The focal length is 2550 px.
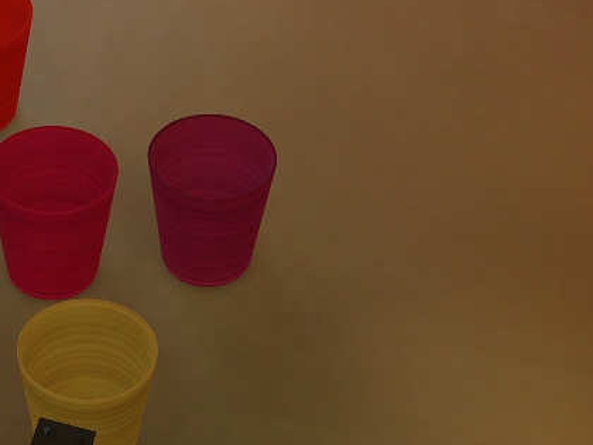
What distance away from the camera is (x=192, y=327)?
1.498 meters

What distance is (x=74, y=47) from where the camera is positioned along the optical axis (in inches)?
66.02

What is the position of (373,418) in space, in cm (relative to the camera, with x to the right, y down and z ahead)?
(4.4, 11.2, 145.5)

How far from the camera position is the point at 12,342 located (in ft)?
4.852

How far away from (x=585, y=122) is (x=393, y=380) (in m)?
0.271

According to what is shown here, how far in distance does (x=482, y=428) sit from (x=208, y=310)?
0.179m

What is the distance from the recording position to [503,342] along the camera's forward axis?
4.941ft

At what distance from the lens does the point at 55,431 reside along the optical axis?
115.6 cm

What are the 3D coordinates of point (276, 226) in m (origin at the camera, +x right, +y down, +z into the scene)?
(-0.013, 0.003, 1.565)

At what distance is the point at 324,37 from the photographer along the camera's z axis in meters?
1.702

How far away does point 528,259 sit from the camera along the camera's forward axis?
1.559m

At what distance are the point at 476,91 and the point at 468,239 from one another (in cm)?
14.2

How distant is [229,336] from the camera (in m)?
1.494

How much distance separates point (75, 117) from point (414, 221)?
0.229m
